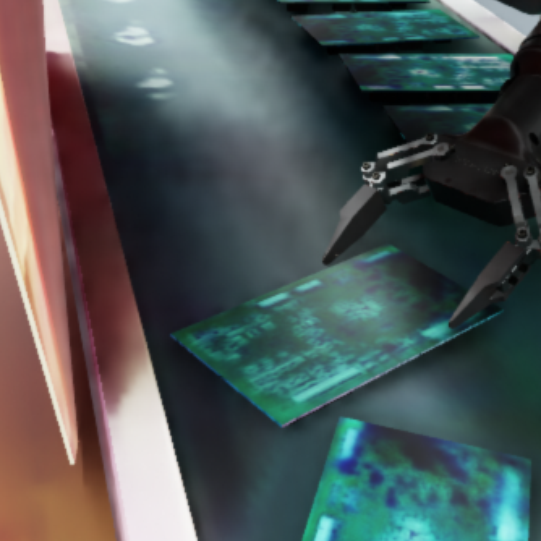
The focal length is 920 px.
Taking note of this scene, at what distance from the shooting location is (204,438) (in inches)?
18.85

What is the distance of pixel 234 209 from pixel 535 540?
34.8 cm

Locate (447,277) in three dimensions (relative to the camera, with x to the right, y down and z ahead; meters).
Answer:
(0.121, 0.006, 0.633)

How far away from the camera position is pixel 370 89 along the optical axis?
0.881m

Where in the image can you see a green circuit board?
(324, 33)

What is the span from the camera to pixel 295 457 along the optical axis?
471 mm

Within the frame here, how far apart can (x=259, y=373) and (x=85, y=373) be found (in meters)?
0.104

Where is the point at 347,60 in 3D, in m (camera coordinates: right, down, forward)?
(0.076, -0.209, 0.945)

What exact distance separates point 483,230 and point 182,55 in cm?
41.9

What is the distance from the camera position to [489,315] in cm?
57.3

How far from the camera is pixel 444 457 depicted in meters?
0.460

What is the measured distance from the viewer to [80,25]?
3.386 ft

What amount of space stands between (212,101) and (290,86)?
0.289 feet

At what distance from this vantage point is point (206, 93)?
88.6 cm

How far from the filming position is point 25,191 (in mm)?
363
